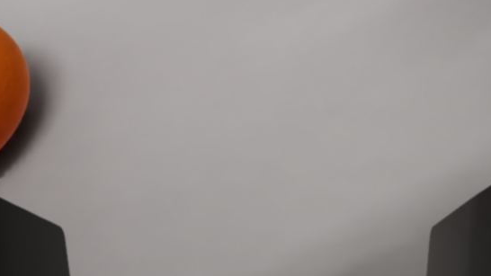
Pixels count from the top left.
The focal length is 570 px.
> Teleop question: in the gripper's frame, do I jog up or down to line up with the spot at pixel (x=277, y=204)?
Down.
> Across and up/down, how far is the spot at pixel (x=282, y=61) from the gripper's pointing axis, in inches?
Right 0.2 inches; down 0.5 inches.
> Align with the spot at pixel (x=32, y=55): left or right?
Left.
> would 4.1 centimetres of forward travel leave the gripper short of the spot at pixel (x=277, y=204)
Yes.
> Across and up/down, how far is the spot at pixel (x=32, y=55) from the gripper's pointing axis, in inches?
Left 4.4 inches; down 1.0 inches.
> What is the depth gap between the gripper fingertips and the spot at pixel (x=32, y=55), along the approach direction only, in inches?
7.5 inches.
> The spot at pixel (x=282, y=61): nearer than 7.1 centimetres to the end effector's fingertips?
No.
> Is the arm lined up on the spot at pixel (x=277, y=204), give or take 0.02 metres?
No.
